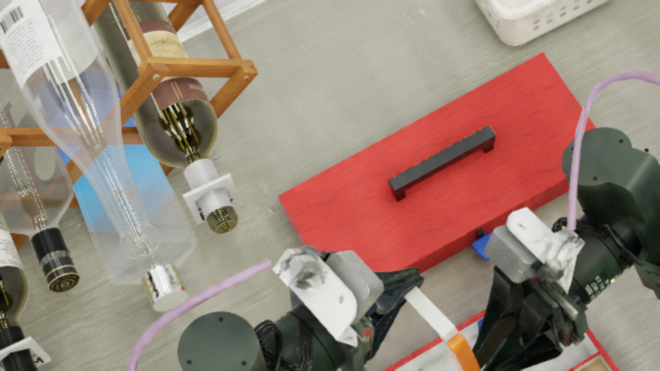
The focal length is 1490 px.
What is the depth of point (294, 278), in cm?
102.0
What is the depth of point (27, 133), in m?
1.378
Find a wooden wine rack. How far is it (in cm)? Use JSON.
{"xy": [151, 68], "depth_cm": 136.4}
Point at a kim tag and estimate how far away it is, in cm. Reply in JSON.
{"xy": [27, 342], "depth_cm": 141.5}
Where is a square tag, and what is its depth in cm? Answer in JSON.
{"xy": [237, 201], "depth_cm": 143.2}
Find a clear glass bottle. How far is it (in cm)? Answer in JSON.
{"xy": [62, 100], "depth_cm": 133.9}
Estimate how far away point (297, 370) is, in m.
1.077
